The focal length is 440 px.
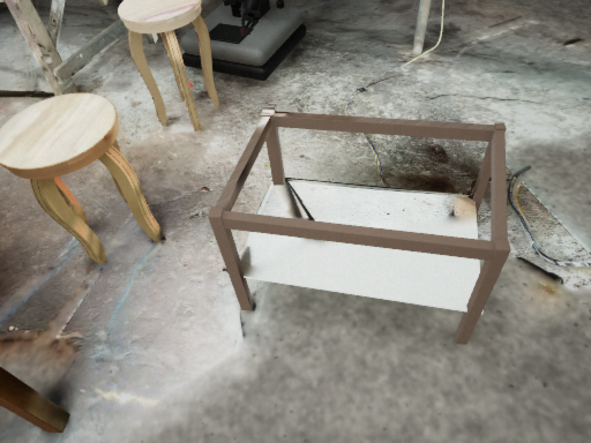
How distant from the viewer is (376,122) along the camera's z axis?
1214 mm

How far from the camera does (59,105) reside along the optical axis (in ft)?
4.328

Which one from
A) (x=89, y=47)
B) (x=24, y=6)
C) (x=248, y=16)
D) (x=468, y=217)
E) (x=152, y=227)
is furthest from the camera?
(x=89, y=47)

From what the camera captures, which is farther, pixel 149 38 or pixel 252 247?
pixel 149 38

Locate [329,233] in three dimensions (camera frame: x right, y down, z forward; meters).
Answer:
(0.076, 0.027, 0.988)

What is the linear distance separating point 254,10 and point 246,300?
43.25 inches

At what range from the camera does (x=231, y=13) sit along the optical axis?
2290 mm

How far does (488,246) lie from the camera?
91.7cm

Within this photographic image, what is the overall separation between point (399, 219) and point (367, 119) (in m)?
0.319

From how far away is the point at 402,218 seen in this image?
1.335 metres

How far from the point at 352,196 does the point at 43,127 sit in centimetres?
92.9

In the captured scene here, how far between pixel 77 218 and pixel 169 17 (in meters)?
0.789

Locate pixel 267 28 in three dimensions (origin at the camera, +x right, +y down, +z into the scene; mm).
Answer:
(-137, -938, 2148)

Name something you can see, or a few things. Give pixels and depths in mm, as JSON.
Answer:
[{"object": "black cord", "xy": [520, 216], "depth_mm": 1490}, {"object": "long grey pole", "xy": [417, 50], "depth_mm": 2192}, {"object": "light wooden round top stool", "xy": [185, 13], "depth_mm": 1616}, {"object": "grey wooden sawhorse", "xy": [42, 40], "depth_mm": 2024}]

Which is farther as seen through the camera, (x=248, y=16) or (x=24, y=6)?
(x=24, y=6)

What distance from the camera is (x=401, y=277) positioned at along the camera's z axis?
1.199 meters

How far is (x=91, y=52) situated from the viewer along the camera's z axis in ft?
7.412

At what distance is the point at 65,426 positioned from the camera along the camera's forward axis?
3.860 ft
